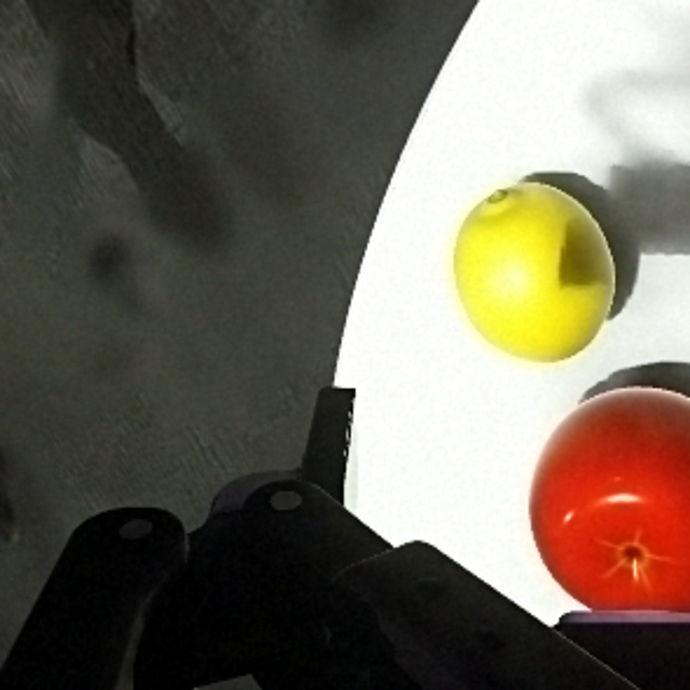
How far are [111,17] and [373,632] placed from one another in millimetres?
1236

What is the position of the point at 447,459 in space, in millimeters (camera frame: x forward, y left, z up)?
(372, -44, -48)

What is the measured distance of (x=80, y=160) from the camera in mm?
1308

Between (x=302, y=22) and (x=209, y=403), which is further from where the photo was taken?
(x=209, y=403)

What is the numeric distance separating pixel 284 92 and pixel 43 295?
585mm

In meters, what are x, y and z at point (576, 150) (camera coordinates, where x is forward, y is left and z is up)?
(0.293, -0.081, 0.068)

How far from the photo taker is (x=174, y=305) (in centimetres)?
136.1

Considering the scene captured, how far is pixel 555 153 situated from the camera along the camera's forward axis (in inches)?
11.65

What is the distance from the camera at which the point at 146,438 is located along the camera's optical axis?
150.9cm

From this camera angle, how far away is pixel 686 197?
0.938ft

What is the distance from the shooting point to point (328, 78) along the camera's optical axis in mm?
1098

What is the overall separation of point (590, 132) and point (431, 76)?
31.53 inches

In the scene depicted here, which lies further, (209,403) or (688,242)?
(209,403)

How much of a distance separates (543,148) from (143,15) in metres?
1.005

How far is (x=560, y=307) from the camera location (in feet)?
0.877

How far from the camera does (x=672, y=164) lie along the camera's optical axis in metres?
0.283

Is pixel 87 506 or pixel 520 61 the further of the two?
pixel 87 506
